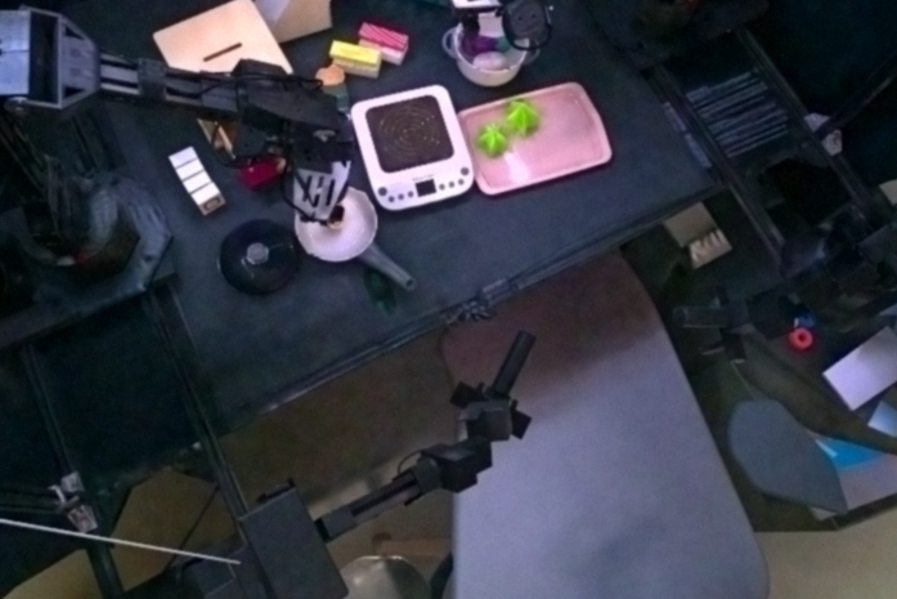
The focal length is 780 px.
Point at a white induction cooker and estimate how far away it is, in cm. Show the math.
Position in the image: (404, 125)
Opposite edges: (397, 92), (430, 203)
Size in pixels = sqrt((430 - 397)**2 + (203 - 92)**2) = 116 px
Real size ~ 18.4 cm
Distance = focal length * real size / size in pixels = 780 * 18.4 / 116 = 123.7 cm
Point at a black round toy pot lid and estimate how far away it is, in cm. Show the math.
Position in the image: (246, 268)
Opposite edges: (217, 258), (301, 258)
Size in pixels = 301 - 217 = 84 px
Real size ~ 11.8 cm
Distance = focal length * real size / size in pixels = 780 * 11.8 / 84 = 109.6 cm
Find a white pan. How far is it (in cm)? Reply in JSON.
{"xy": [322, 237], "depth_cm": 113.7}
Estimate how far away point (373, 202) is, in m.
1.17
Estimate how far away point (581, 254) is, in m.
1.17
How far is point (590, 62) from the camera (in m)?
1.28
